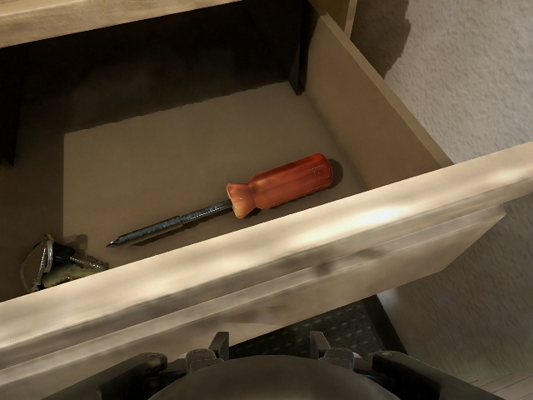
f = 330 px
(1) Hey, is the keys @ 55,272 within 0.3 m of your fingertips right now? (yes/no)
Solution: Yes.
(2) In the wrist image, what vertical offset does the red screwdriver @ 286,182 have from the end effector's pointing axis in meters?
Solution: You need 0.108 m up.
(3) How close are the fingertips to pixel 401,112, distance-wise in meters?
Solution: Something like 0.169 m.
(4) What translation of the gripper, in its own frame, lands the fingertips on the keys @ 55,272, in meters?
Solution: Using the gripper's own axes, the move from the fingertips to the keys @ 55,272 is 0.163 m left, 0.037 m up and 0.066 m forward.
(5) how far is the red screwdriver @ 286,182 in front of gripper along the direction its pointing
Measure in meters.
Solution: About 0.069 m, forward only.
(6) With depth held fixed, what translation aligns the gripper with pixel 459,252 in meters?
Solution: 0.139 m right and 0.053 m up to line up with pixel 459,252.
